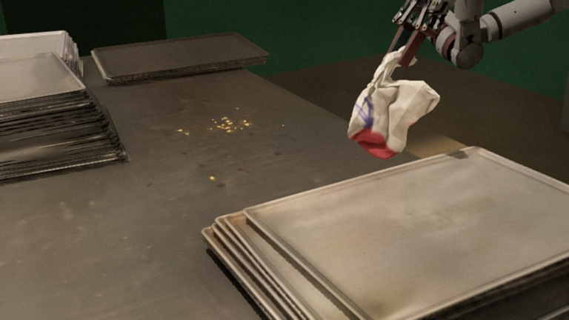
Q: What distance separates the silver baking tray located at 428,225 from the camera? Answer in a sentence.
A: I'd say 35.5 inches.
Q: I need the actual distance from the silver baking tray located at 428,225 to the point at 74,99, not the on-screen one. Tell me briefly.
A: Roughly 27.3 inches in a straight line.
Q: Identify whichever of the white cloth located at 384,115 and the point at 197,164 lies farther from the camera. Answer in a sentence.
A: The point at 197,164 is farther.
Q: Estimate the distance between the camera and the point at 355,250. Tell me briefly.
A: Roughly 33.4 inches.
Q: How far from the point at 197,164 is the white cloth located at 384,115? Tell me briefly.
A: 15.3 inches
